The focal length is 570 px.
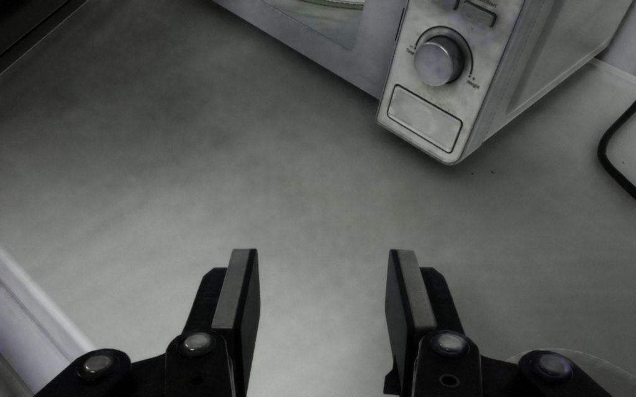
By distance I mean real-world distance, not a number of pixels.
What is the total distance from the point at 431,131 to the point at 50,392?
353 mm

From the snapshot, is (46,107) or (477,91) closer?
(477,91)

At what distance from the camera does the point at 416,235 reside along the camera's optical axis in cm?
38.5

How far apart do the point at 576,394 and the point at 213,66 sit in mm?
448

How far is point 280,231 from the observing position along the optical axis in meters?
0.369

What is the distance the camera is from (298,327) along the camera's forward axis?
0.317 m

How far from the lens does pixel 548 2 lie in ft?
1.197

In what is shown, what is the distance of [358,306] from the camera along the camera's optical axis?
1.097 ft

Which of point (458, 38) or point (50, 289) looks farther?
point (458, 38)

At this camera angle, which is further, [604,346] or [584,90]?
[584,90]

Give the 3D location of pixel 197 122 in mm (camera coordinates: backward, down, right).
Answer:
(-439, -58, -92)

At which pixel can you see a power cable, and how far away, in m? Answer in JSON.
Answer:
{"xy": [605, 165], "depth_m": 0.467}

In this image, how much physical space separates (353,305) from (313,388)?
0.194ft

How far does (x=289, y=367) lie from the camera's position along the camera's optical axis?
0.980ft

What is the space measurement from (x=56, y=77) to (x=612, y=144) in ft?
1.551

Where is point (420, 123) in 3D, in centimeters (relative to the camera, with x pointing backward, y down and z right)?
(-42.4, -5.5, 7.6)

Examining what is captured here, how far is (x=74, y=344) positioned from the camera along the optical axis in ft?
0.985

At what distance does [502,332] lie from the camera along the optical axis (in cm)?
33.7
